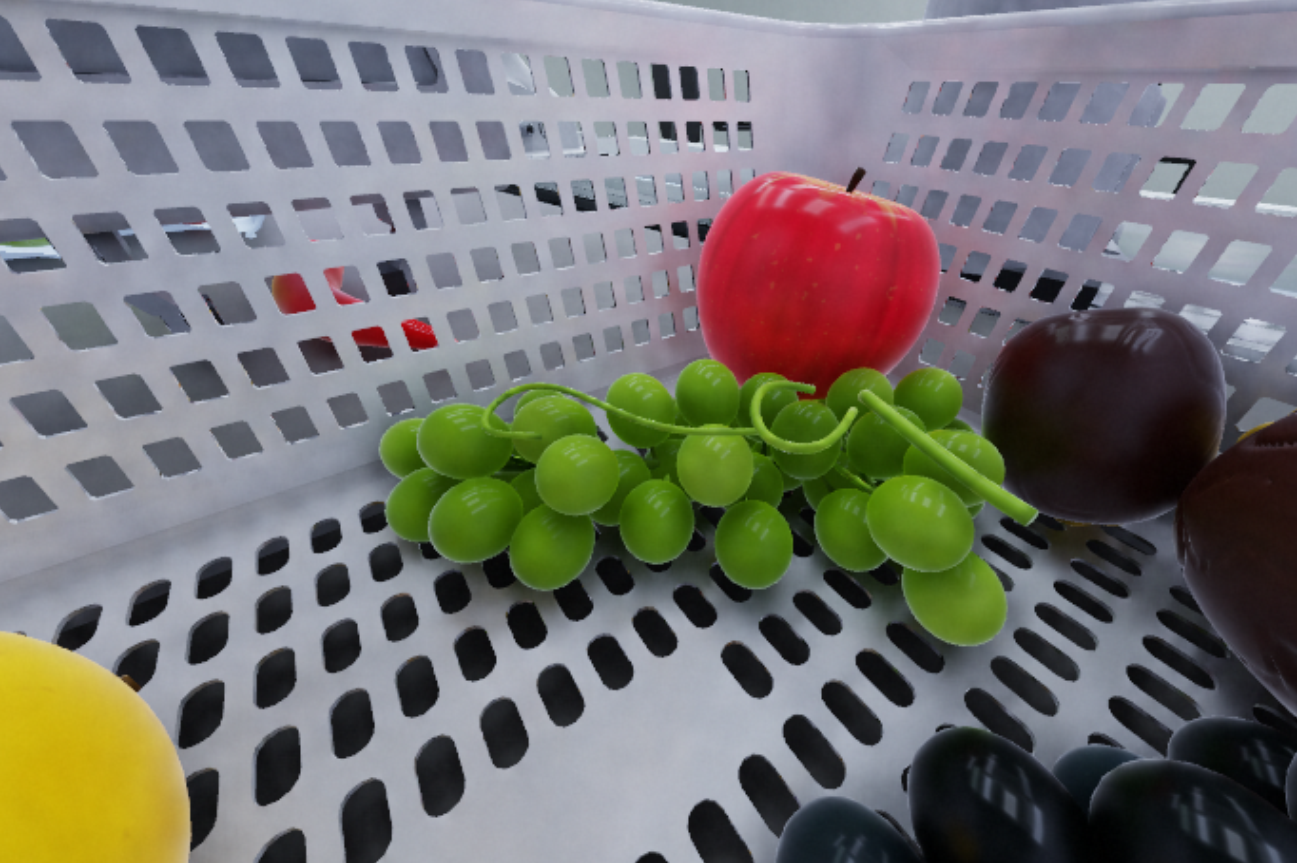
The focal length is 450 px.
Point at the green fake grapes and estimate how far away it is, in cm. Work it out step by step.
Position in the image: (518, 493)
Edge pixels: (386, 432), (1036, 518)
Apparent size = sqrt((1036 - 386)**2 + (518 - 432)**2) = 656 px
Real size ~ 12.8 cm
Distance from the camera = focal length * real size / apparent size = 450 * 12.8 / 656 = 8.8 cm
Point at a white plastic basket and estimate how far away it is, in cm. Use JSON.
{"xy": [605, 761], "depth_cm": 6.9}
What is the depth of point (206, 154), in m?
0.146
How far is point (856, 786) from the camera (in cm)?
6.8
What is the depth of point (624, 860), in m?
0.060
